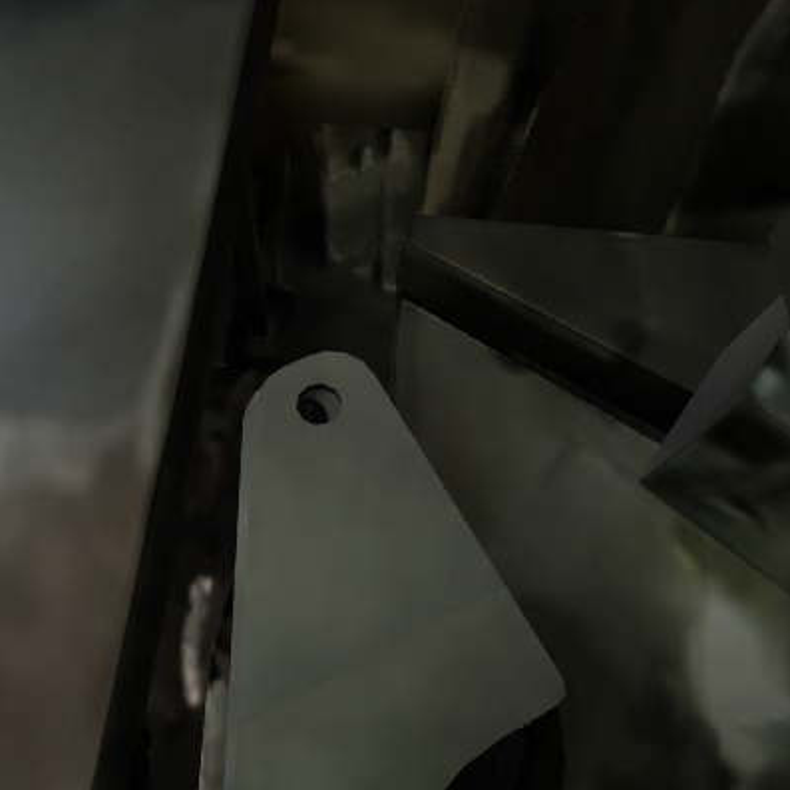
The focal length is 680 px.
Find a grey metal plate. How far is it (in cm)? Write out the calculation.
Location: (396, 617)
Edge pixels: (238, 704), (509, 732)
Span in pixels = √((509 - 238)² + (732 - 704)²) = 272 px
Physical span ≈ 3.9 cm
Distance = focal length · physical span / span in pixels = 680 · 3.9 / 272 = 9.8 cm
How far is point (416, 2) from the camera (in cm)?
134.0
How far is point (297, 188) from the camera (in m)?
1.186
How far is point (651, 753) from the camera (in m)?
0.165
